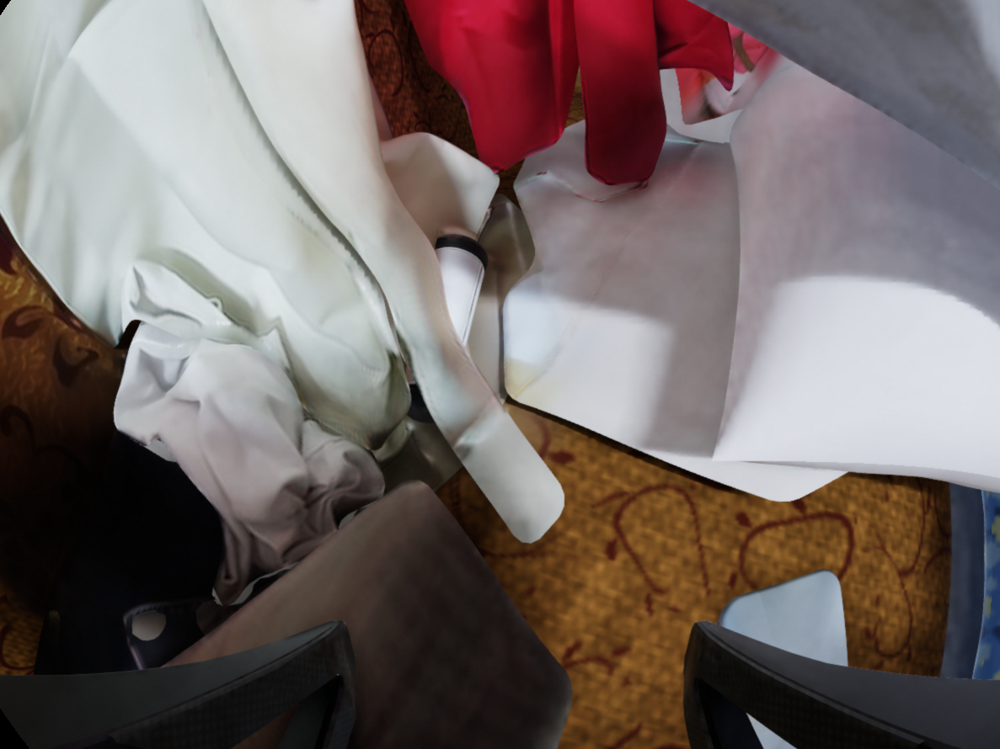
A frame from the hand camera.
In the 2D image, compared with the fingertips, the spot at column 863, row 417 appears higher.
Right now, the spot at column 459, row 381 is 12.8 centimetres from the gripper tips.
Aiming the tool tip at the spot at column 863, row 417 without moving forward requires 12.3 centimetres right and 3.7 centimetres up.
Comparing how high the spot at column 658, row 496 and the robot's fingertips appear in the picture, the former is higher.
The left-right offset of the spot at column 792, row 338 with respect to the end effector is 9.9 centimetres right.
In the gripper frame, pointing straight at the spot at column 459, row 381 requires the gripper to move up.
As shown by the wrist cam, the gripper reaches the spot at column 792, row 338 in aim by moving up.
